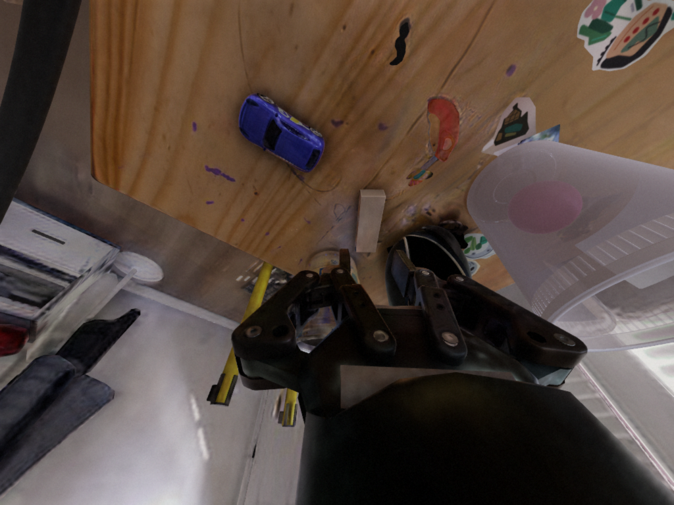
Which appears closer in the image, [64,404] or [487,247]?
[487,247]

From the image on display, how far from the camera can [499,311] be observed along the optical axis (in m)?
0.10

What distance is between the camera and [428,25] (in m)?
0.13

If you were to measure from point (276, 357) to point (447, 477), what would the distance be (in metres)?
0.06

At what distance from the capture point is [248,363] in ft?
0.25

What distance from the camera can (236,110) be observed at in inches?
6.45

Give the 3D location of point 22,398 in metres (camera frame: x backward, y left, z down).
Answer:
(-0.954, 1.470, 0.682)

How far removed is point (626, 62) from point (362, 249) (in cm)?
24.0

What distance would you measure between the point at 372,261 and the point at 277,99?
20.4cm

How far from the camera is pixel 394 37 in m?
0.14

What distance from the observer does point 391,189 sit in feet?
0.69

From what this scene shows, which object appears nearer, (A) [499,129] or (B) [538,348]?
(B) [538,348]

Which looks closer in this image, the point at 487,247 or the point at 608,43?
the point at 608,43

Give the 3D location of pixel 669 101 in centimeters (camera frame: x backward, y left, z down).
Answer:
(-15.9, -25.9, -11.8)

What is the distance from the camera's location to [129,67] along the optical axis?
0.15 meters

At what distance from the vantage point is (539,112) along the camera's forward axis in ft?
0.54

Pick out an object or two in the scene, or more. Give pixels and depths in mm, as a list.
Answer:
- blue toy car (255, 121): 154 mm
- yellow post (284, 418): 1099 mm
- single wooden block (374, 198): 200 mm

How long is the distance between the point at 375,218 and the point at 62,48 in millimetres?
202
